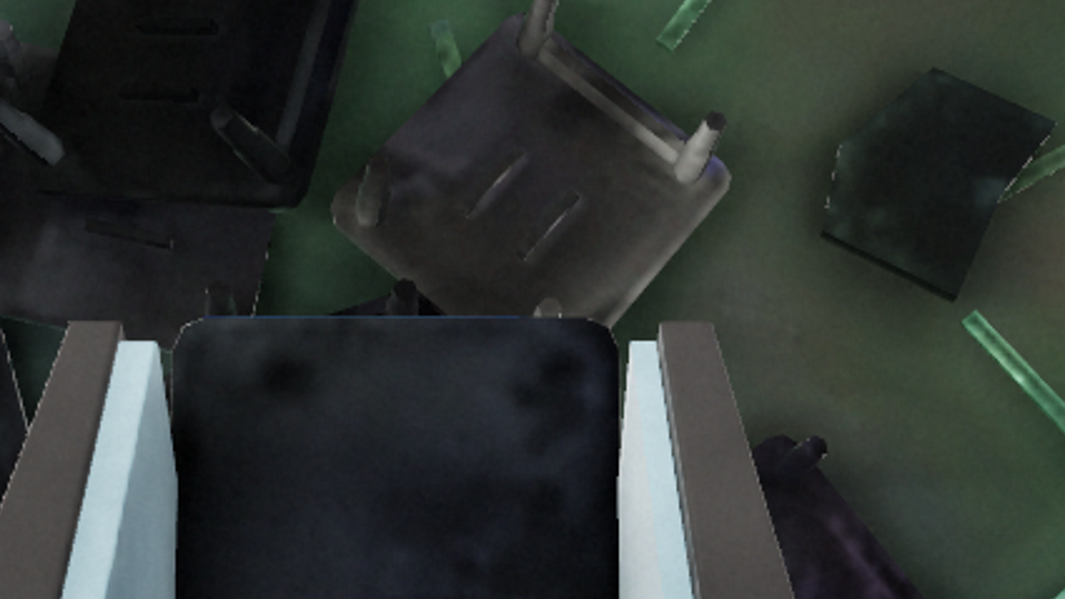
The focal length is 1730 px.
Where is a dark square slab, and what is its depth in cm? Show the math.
Location: (620, 186)
Opposite edges: (433, 308), (623, 84)
Size in the image = √((623 - 433)² + (308 - 84)²) = 294 px
Real size ≈ 4.3 cm
Depth = focal length × real size / size in the image = 1730 × 4.3 / 294 = 25.3 cm
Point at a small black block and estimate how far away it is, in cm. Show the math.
Location: (930, 174)
Opposite edges: (849, 136), (994, 209)
Size in the image = √((994 - 849)² + (209 - 136)²) = 162 px
Real size ≈ 2.2 cm
Depth = focal length × real size / size in the image = 1730 × 2.2 / 162 = 23.5 cm
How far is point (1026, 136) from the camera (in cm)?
24.3
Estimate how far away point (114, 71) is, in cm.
23.8
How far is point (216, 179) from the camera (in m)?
0.225
